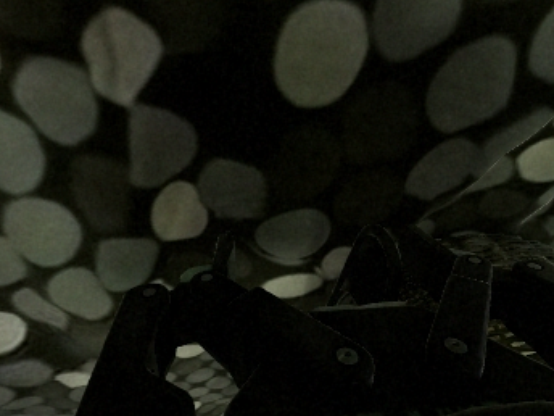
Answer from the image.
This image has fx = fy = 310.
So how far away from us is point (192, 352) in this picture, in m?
I'd say 0.280 m.

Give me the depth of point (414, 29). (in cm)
Around 13.3 cm.

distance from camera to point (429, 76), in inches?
Close to 5.8 in.

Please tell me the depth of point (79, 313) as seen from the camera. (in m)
Its depth is about 0.213 m.

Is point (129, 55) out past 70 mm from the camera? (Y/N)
Y

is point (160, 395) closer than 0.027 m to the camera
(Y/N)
N

